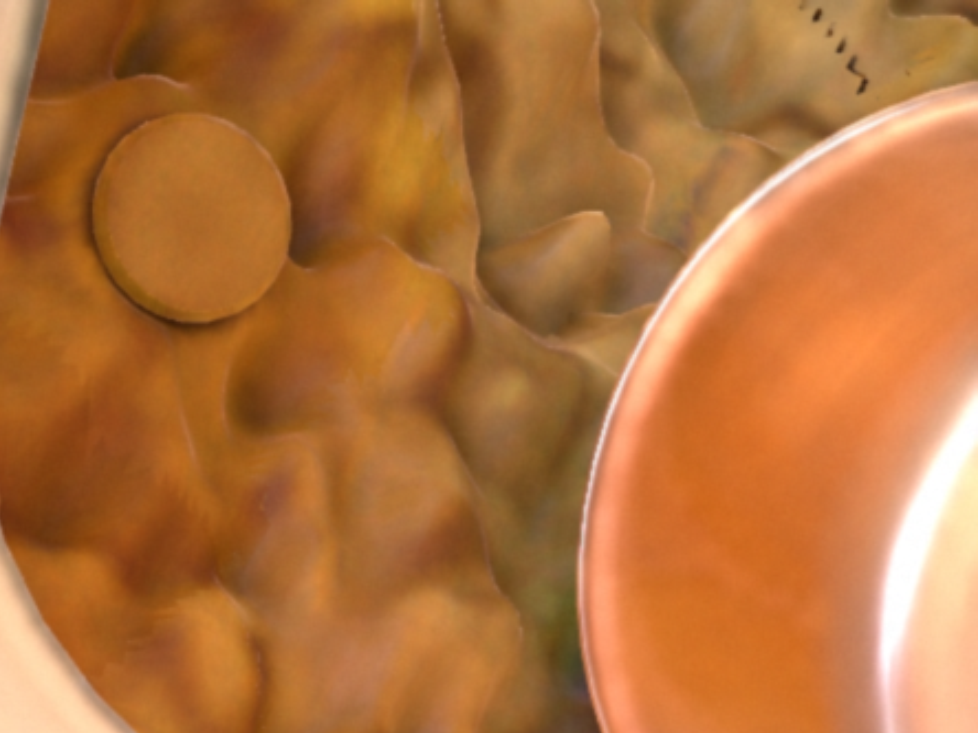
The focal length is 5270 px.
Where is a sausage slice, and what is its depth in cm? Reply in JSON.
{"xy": [197, 258], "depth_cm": 69.8}
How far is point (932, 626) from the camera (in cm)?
63.1
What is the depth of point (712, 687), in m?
0.662
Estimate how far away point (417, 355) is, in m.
0.712
